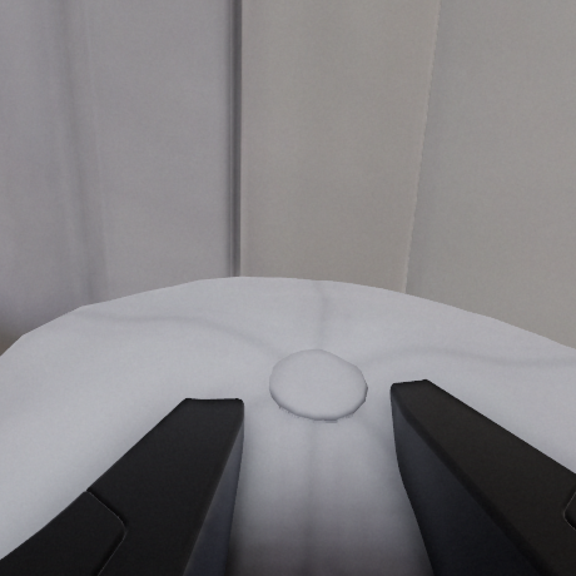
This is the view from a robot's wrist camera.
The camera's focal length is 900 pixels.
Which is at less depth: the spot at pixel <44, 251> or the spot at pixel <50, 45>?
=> the spot at pixel <50, 45>
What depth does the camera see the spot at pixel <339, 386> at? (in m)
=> 0.101 metres
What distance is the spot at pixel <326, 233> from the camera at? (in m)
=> 0.323 metres
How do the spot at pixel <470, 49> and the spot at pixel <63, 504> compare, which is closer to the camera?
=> the spot at pixel <63, 504>
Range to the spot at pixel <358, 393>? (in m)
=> 0.101 metres
